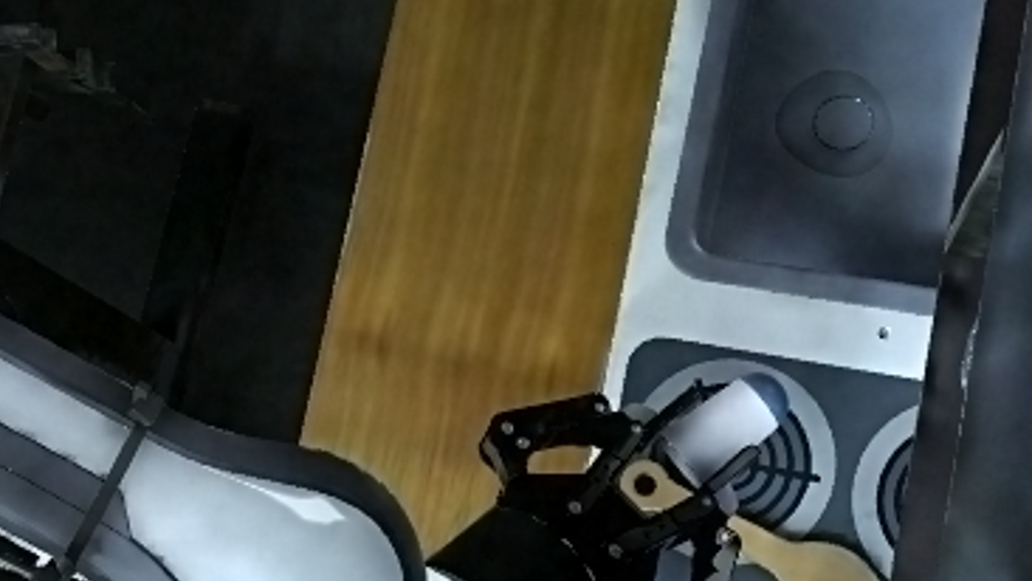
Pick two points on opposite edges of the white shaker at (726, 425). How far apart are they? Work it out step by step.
True size ≈ 6.1 cm
Opposite edges: (674, 463), (781, 386)
Size in the image = √((781 - 674)² + (463 - 386)²) = 132 px
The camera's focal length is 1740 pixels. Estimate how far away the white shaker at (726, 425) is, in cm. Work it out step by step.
Distance from the camera = focal length × true size / size in the image = 1740 × 6.1 / 132 = 80.4 cm
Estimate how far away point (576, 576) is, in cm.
71.7
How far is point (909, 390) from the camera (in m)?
0.98
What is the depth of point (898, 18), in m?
1.08
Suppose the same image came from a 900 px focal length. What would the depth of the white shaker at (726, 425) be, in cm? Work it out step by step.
Distance from the camera = focal length × true size / size in the image = 900 × 6.1 / 132 = 41.6 cm
